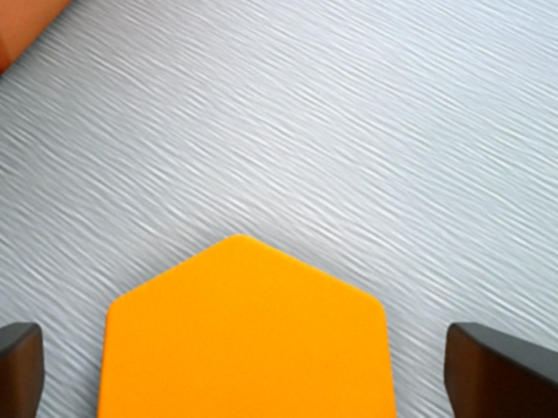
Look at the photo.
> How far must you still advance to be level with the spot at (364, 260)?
Roughly 0.031 metres
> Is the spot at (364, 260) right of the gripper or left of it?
Right
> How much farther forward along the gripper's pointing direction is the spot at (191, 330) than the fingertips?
Roughly 0.007 metres
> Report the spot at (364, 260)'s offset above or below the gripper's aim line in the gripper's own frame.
Up 0.005 metres
